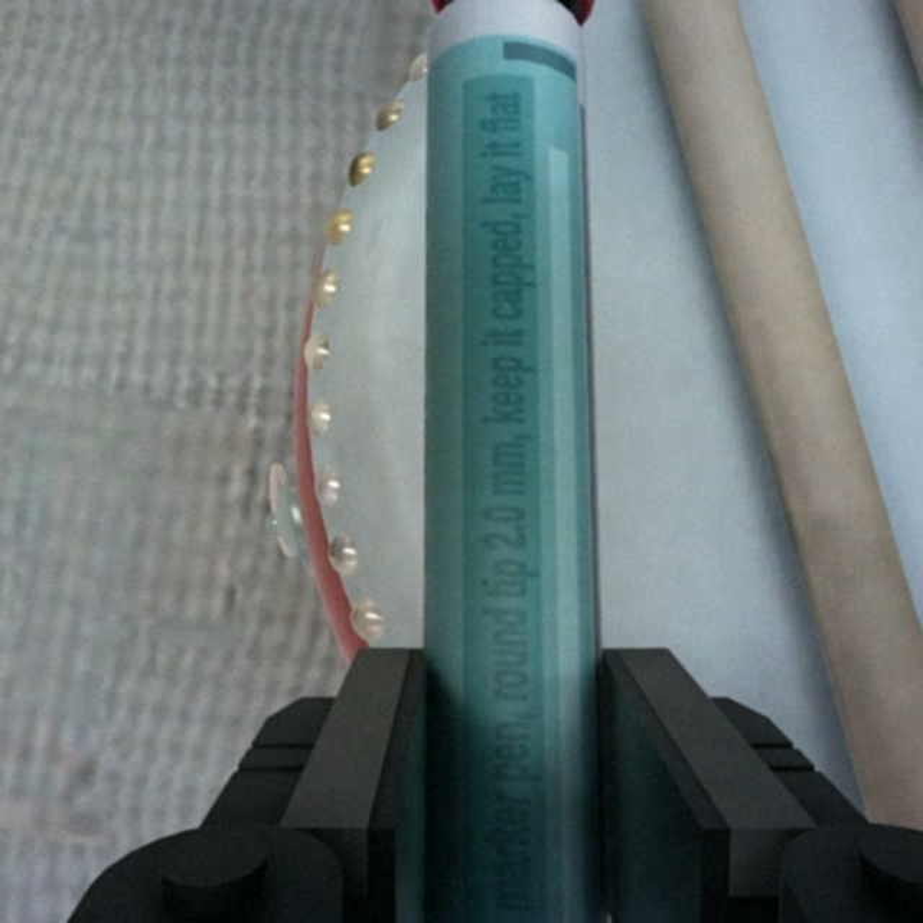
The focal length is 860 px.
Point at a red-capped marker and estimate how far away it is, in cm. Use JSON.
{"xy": [525, 498], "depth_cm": 7.6}
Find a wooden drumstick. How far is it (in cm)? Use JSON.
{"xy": [752, 204], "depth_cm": 14.5}
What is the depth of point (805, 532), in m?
0.141
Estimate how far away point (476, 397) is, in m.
0.078
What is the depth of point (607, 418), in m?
0.154
